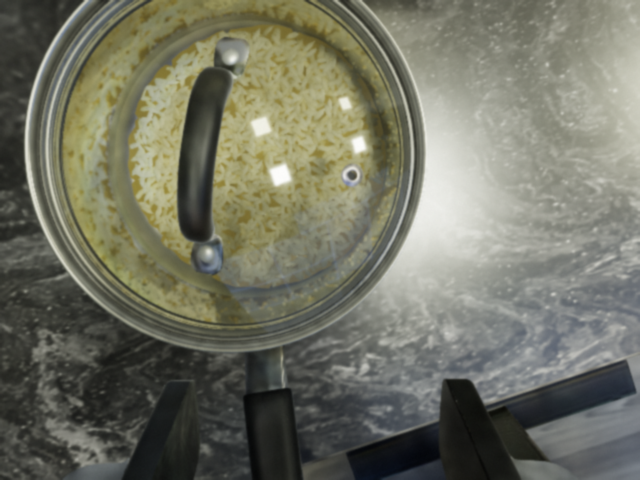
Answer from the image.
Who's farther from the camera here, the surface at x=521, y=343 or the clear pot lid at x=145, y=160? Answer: the surface at x=521, y=343
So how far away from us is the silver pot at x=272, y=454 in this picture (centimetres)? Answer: 25 centimetres
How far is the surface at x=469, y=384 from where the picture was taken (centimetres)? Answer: 13 centimetres
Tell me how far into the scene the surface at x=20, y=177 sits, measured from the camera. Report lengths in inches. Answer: 14 inches
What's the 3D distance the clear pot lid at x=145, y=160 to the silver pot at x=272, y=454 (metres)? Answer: 0.14 metres
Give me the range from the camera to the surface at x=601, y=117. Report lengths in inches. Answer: 13 inches
